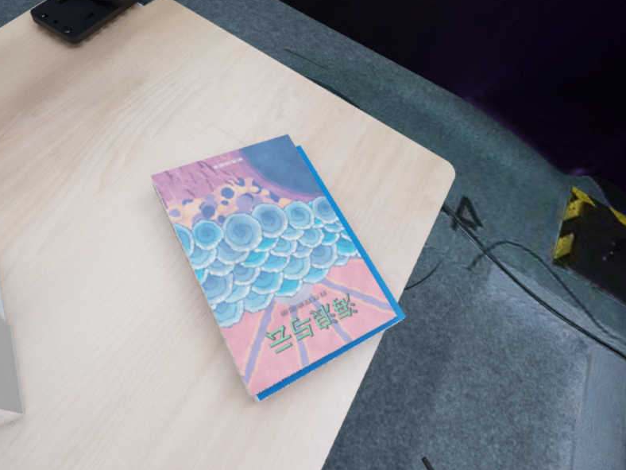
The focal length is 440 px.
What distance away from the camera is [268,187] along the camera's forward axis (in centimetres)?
48.0

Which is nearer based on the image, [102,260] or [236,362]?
[236,362]

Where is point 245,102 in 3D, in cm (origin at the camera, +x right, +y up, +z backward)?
(-9.1, 17.8, -58.5)

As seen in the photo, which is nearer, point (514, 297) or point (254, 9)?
point (514, 297)

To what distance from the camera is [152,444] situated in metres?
0.399

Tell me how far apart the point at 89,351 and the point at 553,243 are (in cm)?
144.8

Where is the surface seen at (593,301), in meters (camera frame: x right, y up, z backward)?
(0.892, -0.210, -1.388)

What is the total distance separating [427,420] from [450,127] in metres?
0.995

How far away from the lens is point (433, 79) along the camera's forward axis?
5.397 feet

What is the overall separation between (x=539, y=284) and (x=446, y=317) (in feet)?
1.173

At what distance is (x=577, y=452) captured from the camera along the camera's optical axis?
1.168 m

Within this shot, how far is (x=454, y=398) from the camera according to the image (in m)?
1.159

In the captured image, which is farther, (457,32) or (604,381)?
(457,32)

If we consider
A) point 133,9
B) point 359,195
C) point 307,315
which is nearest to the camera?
point 307,315

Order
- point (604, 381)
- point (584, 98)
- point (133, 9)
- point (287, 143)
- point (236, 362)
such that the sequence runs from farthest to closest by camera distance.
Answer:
point (584, 98), point (604, 381), point (133, 9), point (287, 143), point (236, 362)

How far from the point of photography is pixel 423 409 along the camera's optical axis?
112.9 cm

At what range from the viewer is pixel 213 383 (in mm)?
430

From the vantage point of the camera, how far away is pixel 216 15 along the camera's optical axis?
1.561 m

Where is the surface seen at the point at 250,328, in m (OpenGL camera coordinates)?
(-0.058, -0.086, -0.411)

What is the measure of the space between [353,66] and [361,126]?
110.1 cm

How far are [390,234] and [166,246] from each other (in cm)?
26.3

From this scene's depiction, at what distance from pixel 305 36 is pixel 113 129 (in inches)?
49.90

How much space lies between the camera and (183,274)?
0.469 metres
